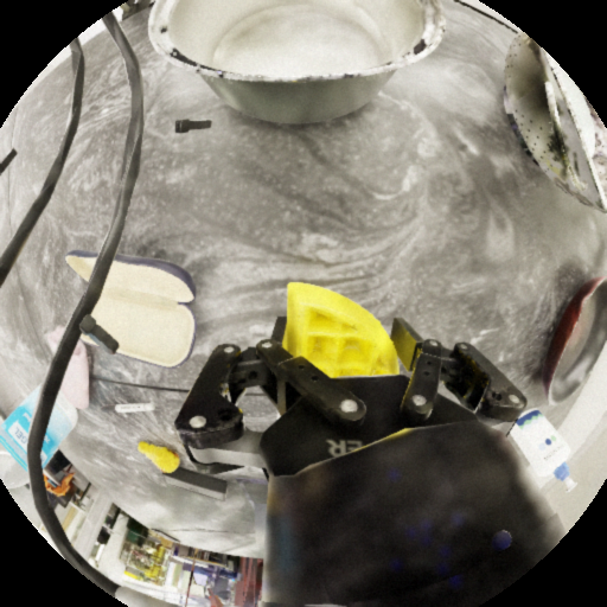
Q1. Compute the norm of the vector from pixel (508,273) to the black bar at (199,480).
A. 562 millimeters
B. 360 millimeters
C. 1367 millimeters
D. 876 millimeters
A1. A. 562 millimeters

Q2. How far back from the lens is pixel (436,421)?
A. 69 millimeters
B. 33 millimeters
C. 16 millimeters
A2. A. 69 millimeters

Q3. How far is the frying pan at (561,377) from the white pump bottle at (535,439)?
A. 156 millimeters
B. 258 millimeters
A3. A. 156 millimeters

